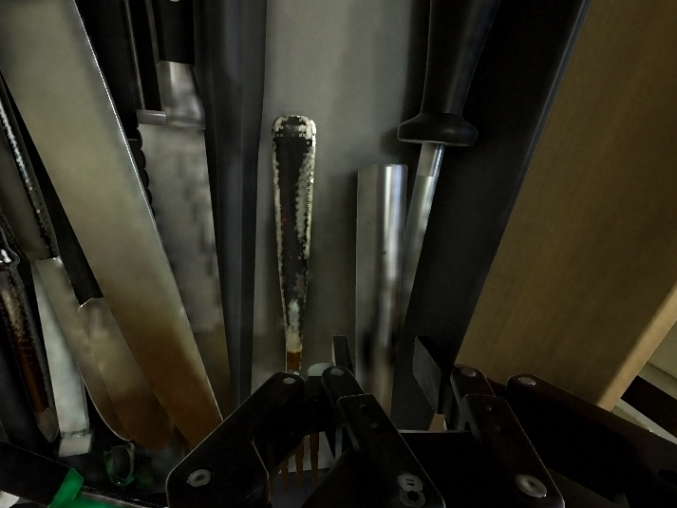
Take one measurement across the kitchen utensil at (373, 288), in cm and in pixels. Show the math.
Physical size: about 2.1 cm
Edges: (356, 288), (400, 290)
Size in pixels = sqrt((400 - 356)^2 + (290 - 288)^2) = 44 px
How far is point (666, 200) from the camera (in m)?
0.11
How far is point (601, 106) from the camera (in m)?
0.13
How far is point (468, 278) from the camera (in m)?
0.15
